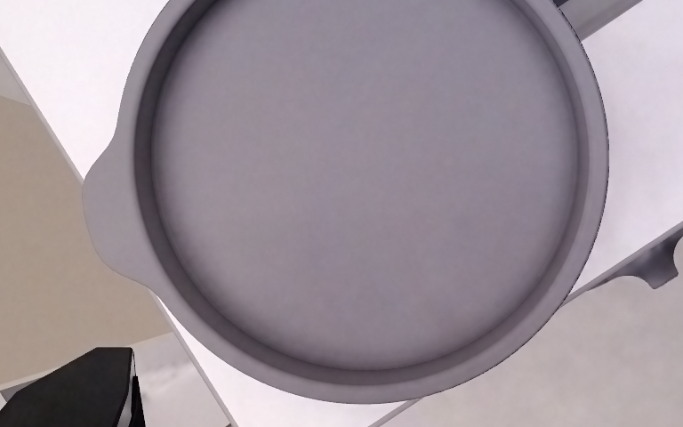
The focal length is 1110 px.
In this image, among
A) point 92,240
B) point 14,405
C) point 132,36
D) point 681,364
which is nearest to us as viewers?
point 14,405

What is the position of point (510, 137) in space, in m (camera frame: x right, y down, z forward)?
(0.023, -0.010, 0.151)

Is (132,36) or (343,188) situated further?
(132,36)

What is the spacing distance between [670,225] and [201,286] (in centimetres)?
11.0

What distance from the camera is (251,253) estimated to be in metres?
0.16

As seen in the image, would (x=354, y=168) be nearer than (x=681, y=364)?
Yes

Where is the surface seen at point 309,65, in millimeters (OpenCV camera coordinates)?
(-4, -20, 153)

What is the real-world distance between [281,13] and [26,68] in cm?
10.4

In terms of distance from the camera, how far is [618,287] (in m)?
0.89

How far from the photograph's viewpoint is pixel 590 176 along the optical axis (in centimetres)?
14.2

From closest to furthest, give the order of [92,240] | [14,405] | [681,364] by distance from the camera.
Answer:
[14,405], [92,240], [681,364]

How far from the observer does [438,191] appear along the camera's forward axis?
0.501 feet

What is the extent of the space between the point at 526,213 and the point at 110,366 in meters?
0.07

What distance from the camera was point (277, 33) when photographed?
0.500 feet

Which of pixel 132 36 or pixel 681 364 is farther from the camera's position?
pixel 681 364

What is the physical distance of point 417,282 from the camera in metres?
0.15

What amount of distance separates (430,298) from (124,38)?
11.2 cm

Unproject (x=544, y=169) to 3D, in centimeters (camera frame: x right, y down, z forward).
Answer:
(2.8, -0.6, 15.1)

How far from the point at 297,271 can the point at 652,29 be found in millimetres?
109

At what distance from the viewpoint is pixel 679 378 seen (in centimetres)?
88.4

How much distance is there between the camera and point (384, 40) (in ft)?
0.50

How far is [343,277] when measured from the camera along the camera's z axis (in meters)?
0.15

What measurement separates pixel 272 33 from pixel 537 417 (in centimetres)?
78.4
